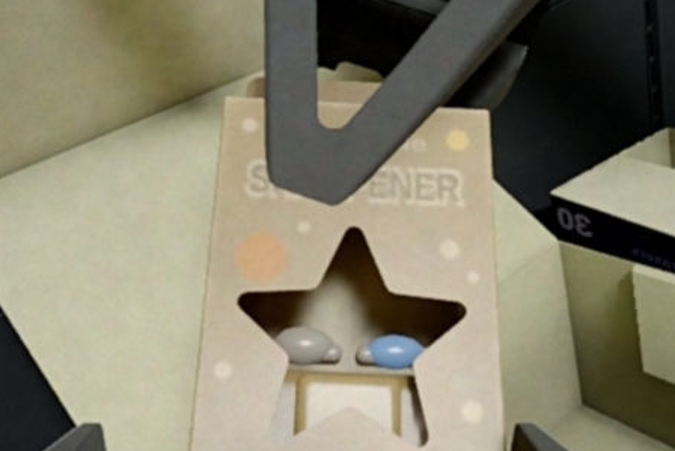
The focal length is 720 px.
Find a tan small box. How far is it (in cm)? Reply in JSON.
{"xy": [357, 305], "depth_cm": 15.5}
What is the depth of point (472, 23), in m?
0.133
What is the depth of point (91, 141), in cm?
31.3
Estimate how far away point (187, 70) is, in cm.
31.9
